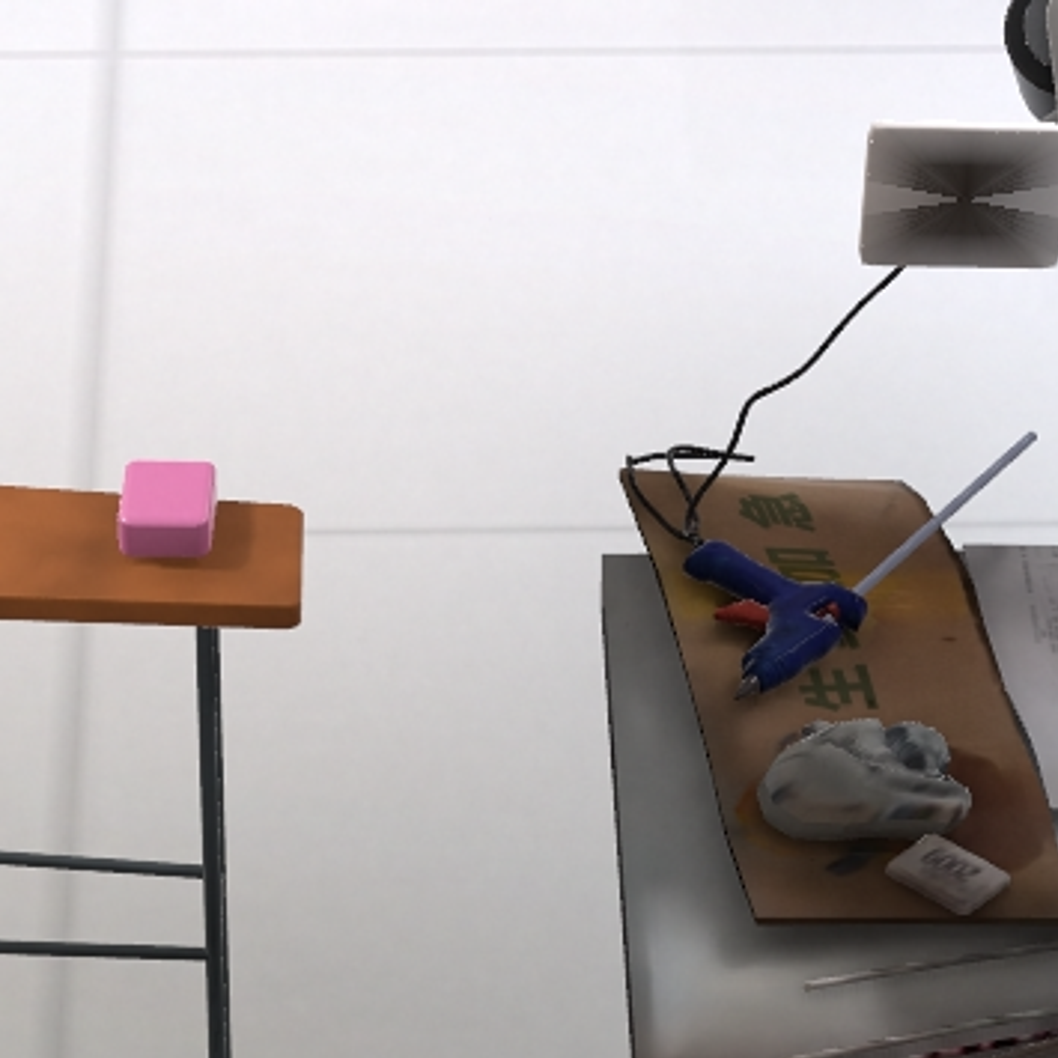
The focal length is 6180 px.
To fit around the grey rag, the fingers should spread 0.11 metres.
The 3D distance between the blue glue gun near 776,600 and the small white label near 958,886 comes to 0.26 metres.
